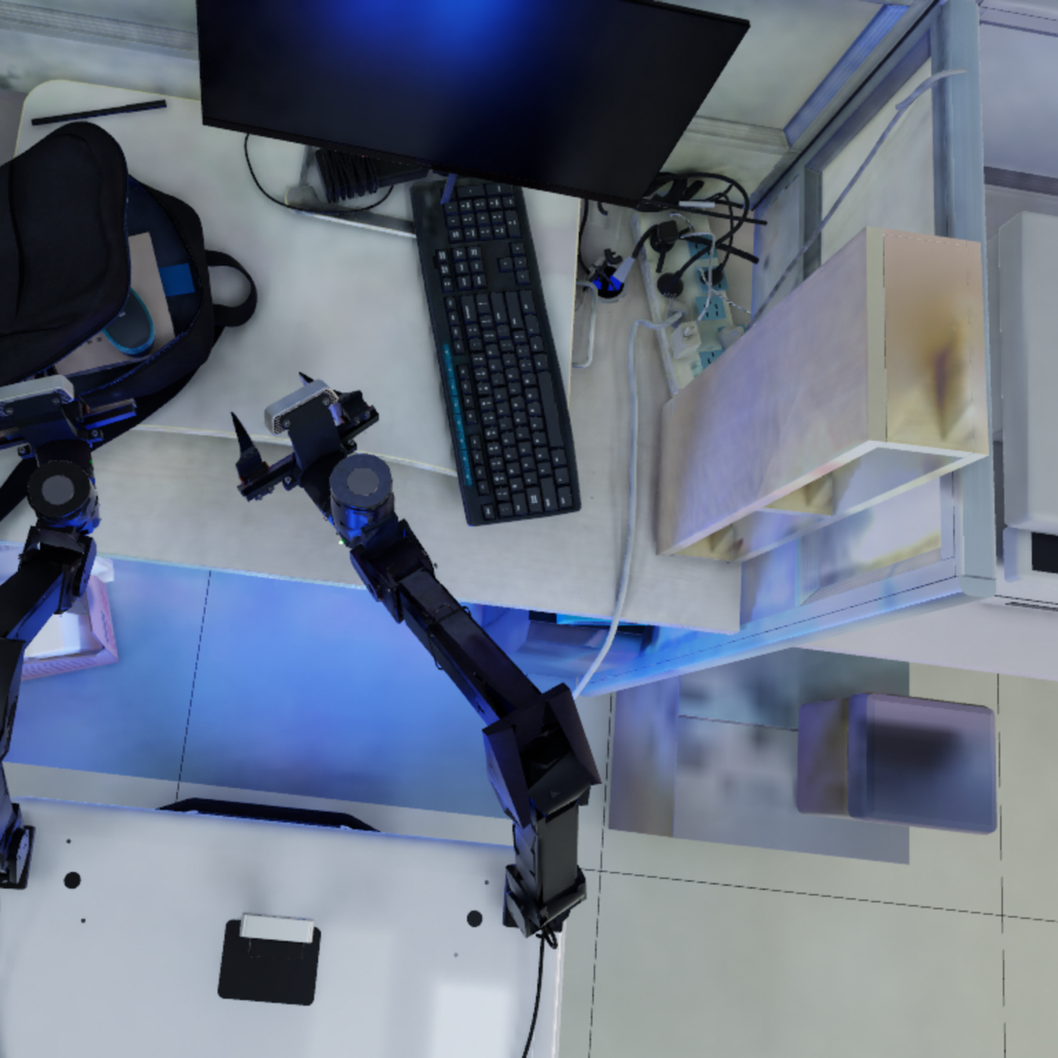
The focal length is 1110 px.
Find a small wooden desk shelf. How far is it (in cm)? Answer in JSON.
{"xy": [903, 408], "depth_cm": 96.5}
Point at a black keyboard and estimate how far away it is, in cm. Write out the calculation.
Location: (502, 296)
Edge pixels: (466, 177), (526, 519)
Apparent size = √((526 − 466)² + (519 − 177)²) = 347 px
Actual size ≈ 44.8 cm
Depth = focal length × actual size ÷ apparent size = 1110 × 44.8 ÷ 347 = 143.3 cm
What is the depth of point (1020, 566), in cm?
123.2
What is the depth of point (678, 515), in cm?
138.0
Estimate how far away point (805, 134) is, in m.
1.395
